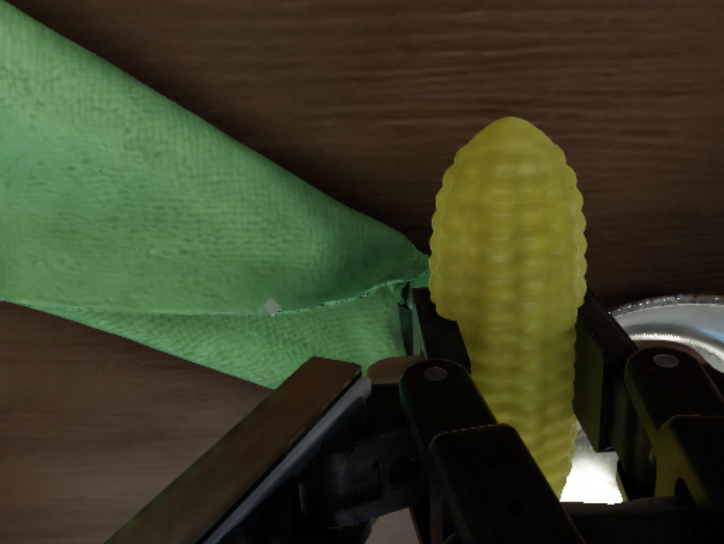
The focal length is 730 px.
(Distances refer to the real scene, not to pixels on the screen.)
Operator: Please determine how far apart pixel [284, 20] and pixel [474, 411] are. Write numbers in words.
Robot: One hundred forty millimetres.
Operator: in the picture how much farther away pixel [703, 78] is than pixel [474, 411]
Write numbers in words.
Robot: One hundred eight millimetres.
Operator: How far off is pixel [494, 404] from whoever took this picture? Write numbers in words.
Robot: One hundred forty-nine millimetres.
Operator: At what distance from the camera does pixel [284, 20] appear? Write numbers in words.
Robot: Two hundred nine millimetres.
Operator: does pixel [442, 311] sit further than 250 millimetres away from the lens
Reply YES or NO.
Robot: NO.
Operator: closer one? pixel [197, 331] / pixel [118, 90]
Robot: Pixel [118, 90].
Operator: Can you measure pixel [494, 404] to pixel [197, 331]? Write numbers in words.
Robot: One hundred seventeen millimetres.
